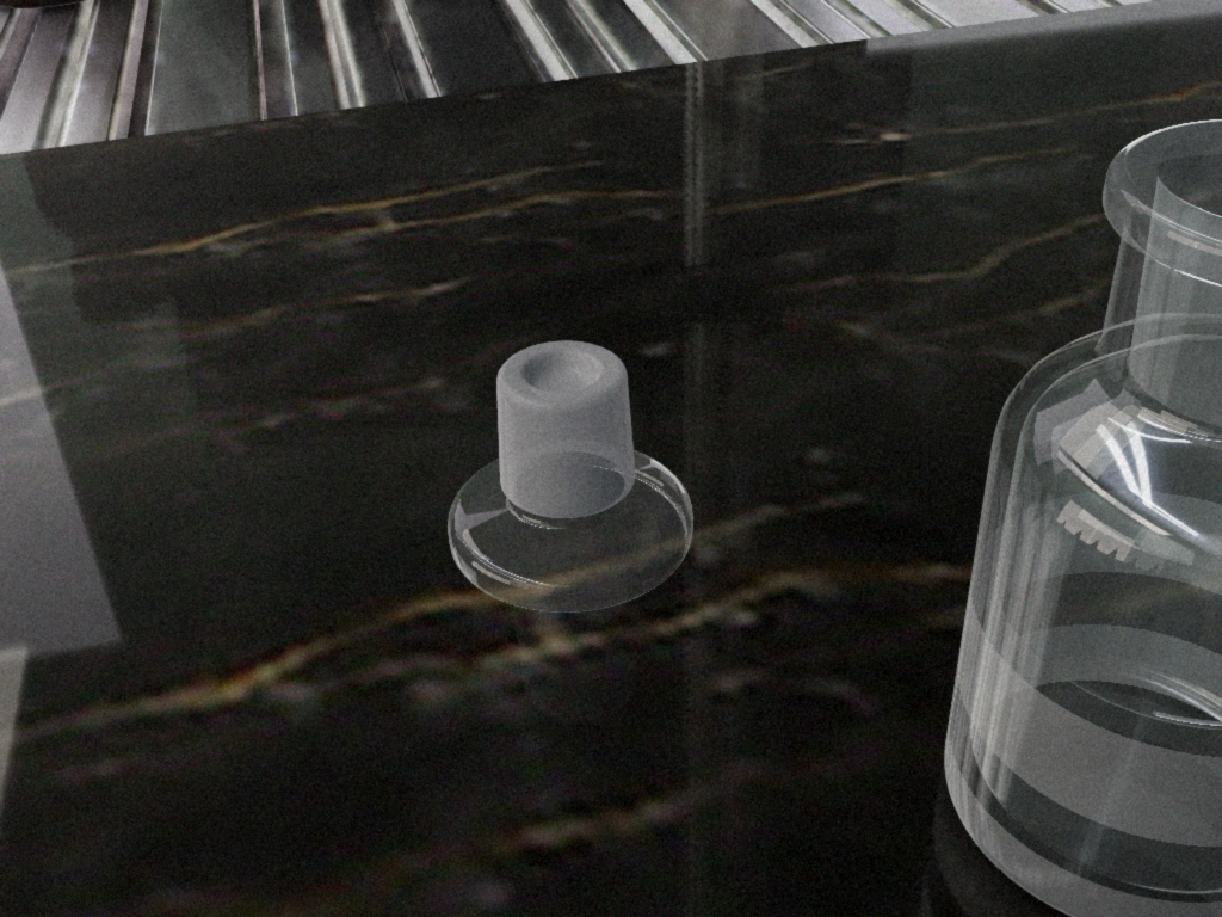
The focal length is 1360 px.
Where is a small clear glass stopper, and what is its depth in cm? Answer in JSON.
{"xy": [571, 424], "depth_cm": 19.0}
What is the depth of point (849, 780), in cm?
17.2
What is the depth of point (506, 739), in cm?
18.0
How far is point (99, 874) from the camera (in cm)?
16.4
